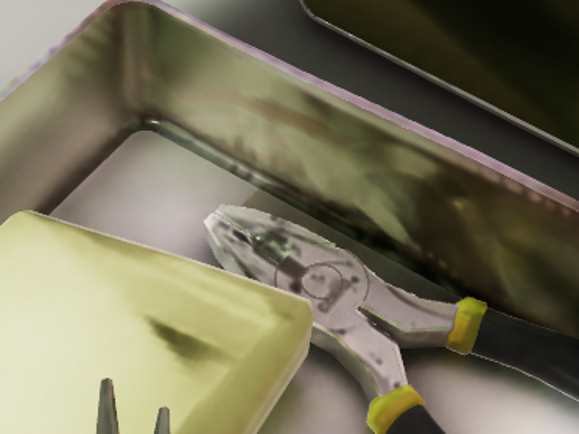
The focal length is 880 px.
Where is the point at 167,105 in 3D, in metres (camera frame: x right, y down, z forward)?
(-0.035, -0.032, 0.256)

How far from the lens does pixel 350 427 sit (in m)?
0.208

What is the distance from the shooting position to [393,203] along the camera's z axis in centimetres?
22.8

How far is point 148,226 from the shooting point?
0.241m

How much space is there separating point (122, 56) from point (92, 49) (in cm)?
1.4

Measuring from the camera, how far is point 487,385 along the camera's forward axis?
0.217 metres

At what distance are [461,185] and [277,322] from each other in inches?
2.19

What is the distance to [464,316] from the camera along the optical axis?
21.5 centimetres

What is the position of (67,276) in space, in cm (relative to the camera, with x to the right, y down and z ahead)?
(-5.1, 1.3, 19.7)

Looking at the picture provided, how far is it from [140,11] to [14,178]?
0.055 m

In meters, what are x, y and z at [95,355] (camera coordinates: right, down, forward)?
(-0.042, 0.030, 0.186)

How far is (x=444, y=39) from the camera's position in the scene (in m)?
0.270

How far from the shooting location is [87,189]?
248 mm

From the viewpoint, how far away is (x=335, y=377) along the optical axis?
0.216m

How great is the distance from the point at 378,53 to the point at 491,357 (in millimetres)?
113

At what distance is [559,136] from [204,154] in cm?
10.3

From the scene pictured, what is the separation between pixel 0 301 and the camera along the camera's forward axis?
7.61 inches

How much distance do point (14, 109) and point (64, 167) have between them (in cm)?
3.3
